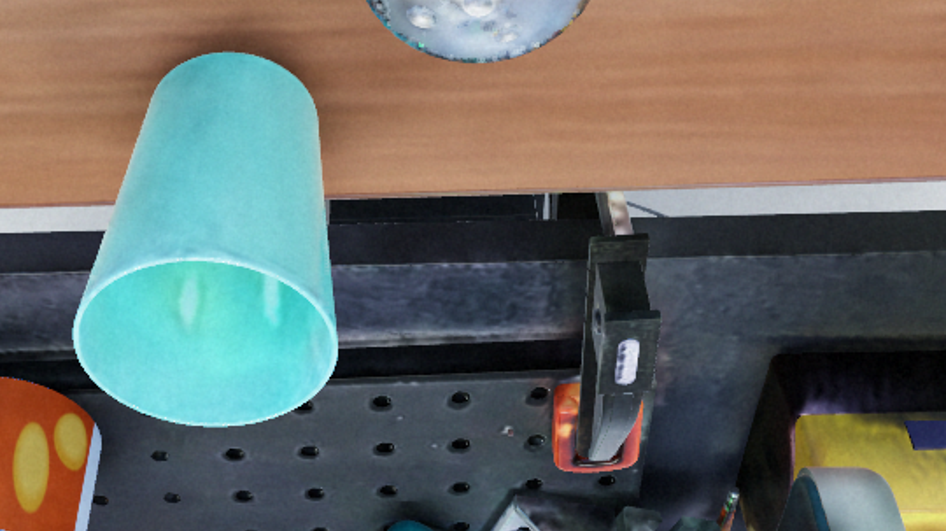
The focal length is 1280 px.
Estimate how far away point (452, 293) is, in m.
0.40
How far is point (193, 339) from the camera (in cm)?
26.4
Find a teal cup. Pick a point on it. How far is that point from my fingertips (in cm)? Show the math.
Where the fingertips would meet: pixel (374, 453), depth ≈ 11.8 cm
Teal cup: pixel (177, 314), depth ≈ 26.7 cm
Ahead = object depth − fingertip depth = 26.7 − 11.8 = 14.9 cm
Right of the fingertips ≈ -4.2 cm
Down from the fingertips ≈ 0.6 cm
Total distance = √(ahead² + right² + down²) = √(14.9² + (-4.2)² + 0.6²) = 15.5 cm
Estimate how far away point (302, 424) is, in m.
0.42
